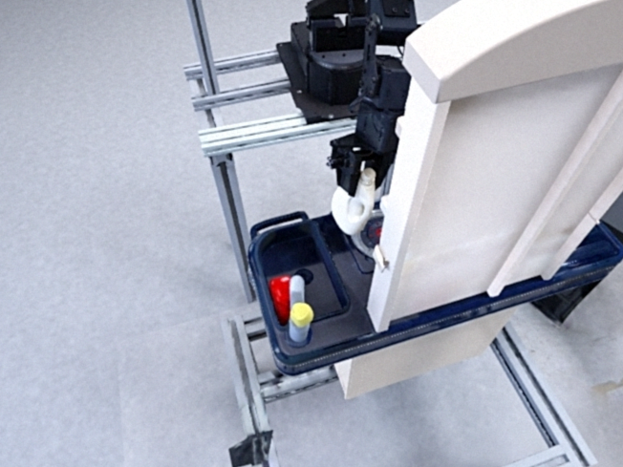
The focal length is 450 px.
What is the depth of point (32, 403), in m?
0.983
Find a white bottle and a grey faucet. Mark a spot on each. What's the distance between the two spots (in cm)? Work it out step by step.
White bottle: pixel (342, 207), depth ~ 52.9 cm
Grey faucet: pixel (304, 312), depth ~ 45.9 cm
Gap across the image ~ 11.9 cm
Depth gap = 52.9 - 45.9 = 7.0 cm
Distance = sqrt(gap across the image**2 + depth gap**2) = sqrt(11.9**2 + 7.0**2) = 13.8 cm
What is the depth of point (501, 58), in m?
0.244
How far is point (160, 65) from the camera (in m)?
1.722
